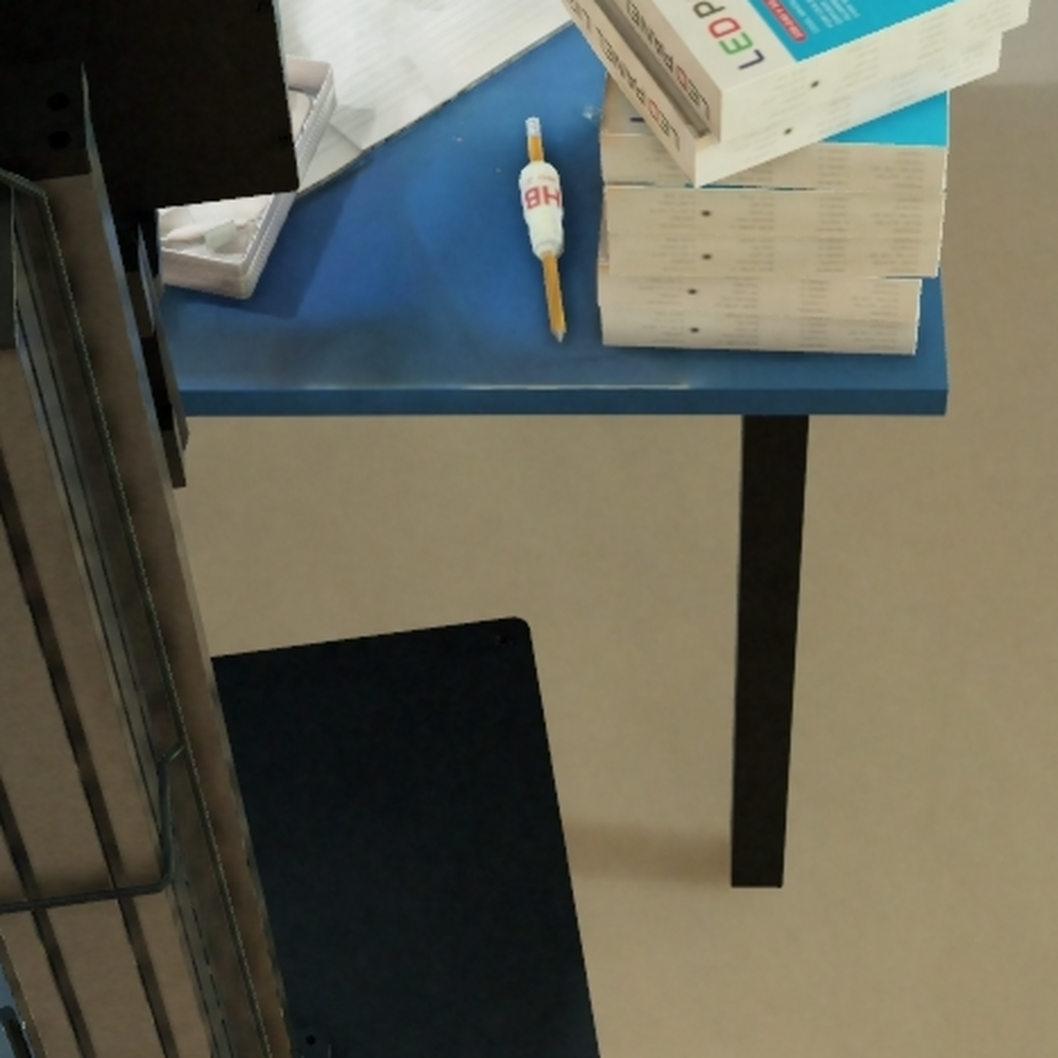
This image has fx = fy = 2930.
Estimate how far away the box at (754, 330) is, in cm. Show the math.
Real size ≈ 17.4 cm
Endpoints: (603, 326), (917, 335)
Size in pixels = √((917 - 603)² + (335 - 326)²) = 314 px
Depth = focal length · real size / size in pixels = 2930 · 17.4 / 314 = 162.4 cm
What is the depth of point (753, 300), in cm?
160.6
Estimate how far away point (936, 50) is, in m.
1.469
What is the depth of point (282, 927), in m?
1.880
